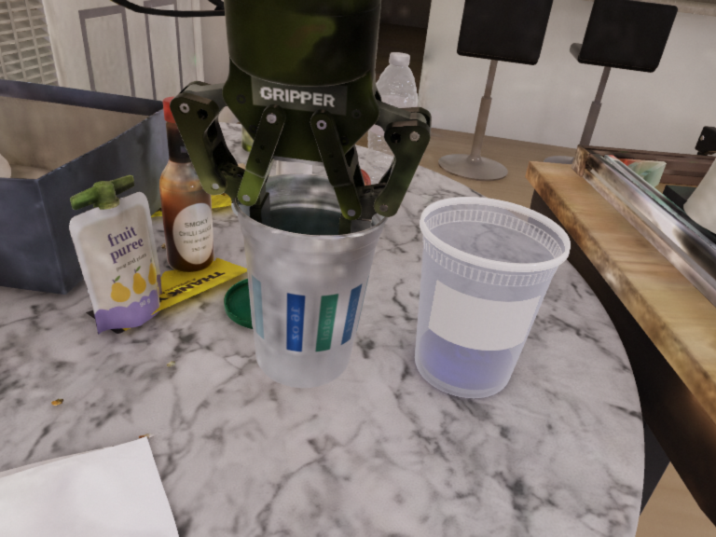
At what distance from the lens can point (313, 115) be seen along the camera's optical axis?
284 mm

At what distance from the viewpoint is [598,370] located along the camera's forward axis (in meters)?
0.505

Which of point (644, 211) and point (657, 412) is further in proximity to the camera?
point (644, 211)

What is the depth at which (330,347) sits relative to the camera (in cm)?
35.6

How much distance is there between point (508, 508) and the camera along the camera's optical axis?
0.371 metres

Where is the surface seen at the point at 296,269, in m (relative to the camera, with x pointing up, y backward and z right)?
(-0.001, -0.315, -0.035)

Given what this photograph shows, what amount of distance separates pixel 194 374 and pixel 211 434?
0.225ft

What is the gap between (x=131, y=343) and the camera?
48.4 centimetres

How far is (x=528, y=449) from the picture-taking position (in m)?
0.417

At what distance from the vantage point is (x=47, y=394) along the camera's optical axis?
1.397 feet

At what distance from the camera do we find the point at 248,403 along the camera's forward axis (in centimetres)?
43.5

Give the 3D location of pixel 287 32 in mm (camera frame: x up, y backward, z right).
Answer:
(102, -239, -30)

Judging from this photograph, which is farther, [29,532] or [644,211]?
[644,211]

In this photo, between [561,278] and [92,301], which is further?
[561,278]

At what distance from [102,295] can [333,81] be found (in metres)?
0.317

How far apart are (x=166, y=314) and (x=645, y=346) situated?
0.474 metres

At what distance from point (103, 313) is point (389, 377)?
0.833ft
